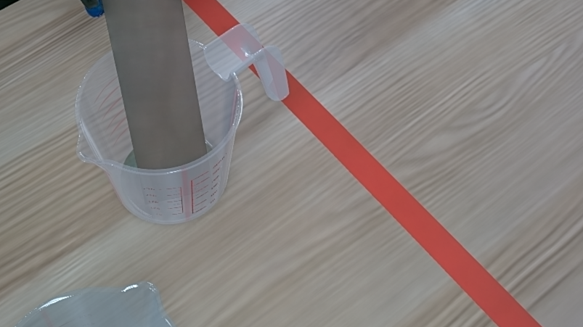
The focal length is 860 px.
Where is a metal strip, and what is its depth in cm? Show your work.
Pixel: (157, 127)
Edge pixels: (112, 51), (187, 37)
Size in pixels = √((187 - 112)² + (51 - 37)²) = 76 px
Real size ≈ 4.3 cm
Depth = focal length × real size / size in pixels = 860 × 4.3 / 76 = 48.7 cm
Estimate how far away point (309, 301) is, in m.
0.508
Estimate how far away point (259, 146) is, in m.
0.569
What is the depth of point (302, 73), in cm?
60.4
